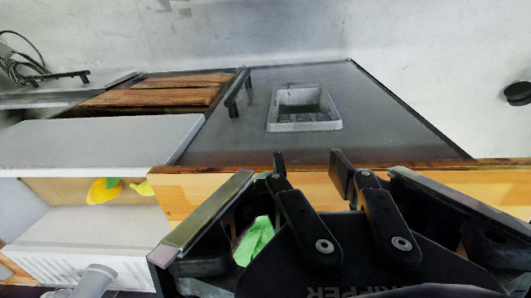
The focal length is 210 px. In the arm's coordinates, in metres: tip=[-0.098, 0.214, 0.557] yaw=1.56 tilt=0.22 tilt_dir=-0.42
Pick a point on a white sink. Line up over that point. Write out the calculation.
White sink: pixel (155, 147)
Spot straight below the gripper: (291, 47)
Gap right in the image ≈ -0.182 m
Gap up in the image ≈ -0.047 m
Image right, in the arm's axes = (cos(yaw), sin(yaw)) = (cos(1.56), sin(1.56)) = (0.011, 1.000)
Image up, in the arm's axes = (-sin(yaw), cos(yaw)) = (-1.000, 0.011)
Move = gap right × image right + gap up × image up = -0.182 × (0.011, 1.000) + (-0.047) × (-1.000, 0.011) = (0.045, -0.183) m
Target = tip + move = (-0.098, 0.214) + (0.045, -0.183) = (-0.053, 0.031) m
Length of the move = √(0.045² + (-0.183)²) = 0.188 m
Lined up already (within 0.02 m)? 0.188 ≥ 0.02, so no
